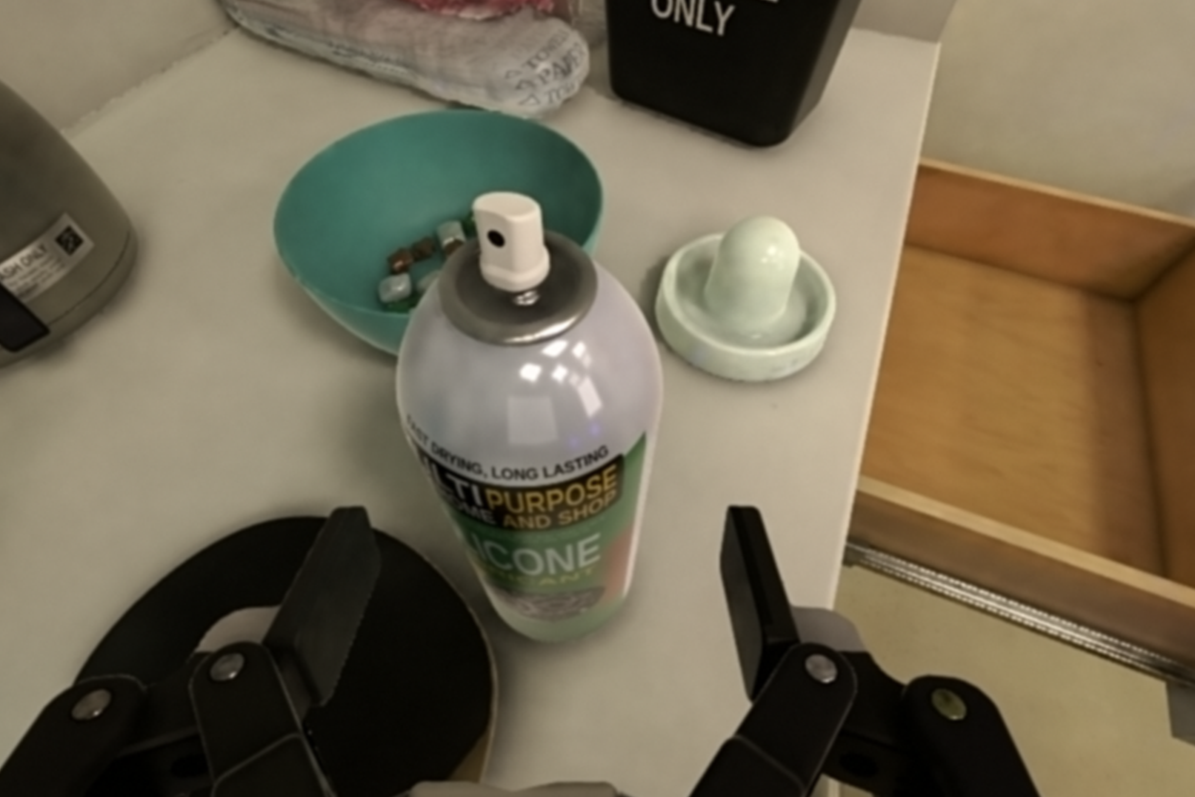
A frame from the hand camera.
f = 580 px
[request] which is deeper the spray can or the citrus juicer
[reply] The citrus juicer
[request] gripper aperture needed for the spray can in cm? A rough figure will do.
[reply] 6 cm
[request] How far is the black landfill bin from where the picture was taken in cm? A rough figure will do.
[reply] 36 cm
